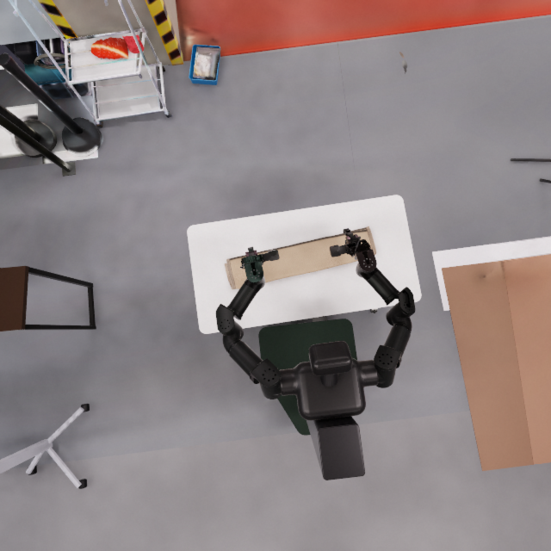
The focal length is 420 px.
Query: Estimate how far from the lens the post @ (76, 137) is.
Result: 10.3 feet
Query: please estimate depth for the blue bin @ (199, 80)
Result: 10.4 feet
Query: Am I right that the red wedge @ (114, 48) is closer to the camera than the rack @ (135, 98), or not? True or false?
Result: True
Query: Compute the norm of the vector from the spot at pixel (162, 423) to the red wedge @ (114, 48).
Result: 8.3 feet
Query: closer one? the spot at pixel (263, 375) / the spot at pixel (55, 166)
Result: The spot at pixel (263, 375)
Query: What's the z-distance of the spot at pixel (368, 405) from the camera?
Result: 9.5 feet
